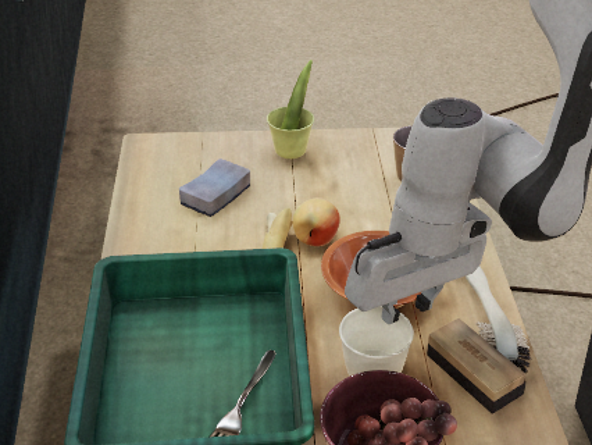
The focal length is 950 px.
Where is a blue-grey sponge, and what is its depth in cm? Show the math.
Location: (209, 184)
Edge pixels: (187, 208), (243, 166)
Apparent size = sqrt((243 - 187)^2 + (208 - 166)^2) = 70 px
Physical size: about 11.6 cm
Depth = focal length * physical size / apparent size = 950 * 11.6 / 70 = 157.4 cm
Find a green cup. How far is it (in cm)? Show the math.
Location: (293, 149)
Edge pixels: (271, 132), (309, 132)
Apparent size = 309 - 271 = 38 px
Physical size: about 6.5 cm
Depth = focal length * physical size / apparent size = 950 * 6.5 / 38 = 162.5 cm
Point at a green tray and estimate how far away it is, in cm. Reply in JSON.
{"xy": [174, 321], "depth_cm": 128.9}
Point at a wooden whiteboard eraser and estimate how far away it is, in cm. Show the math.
Location: (487, 366)
Edge pixels: (437, 329), (515, 400)
Apparent size = sqrt((515 - 437)^2 + (400 - 329)^2) = 105 px
Physical size: about 13.2 cm
Depth = focal length * physical size / apparent size = 950 * 13.2 / 105 = 119.4 cm
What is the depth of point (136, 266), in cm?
129.4
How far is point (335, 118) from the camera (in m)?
2.629
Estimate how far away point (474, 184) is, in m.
1.140
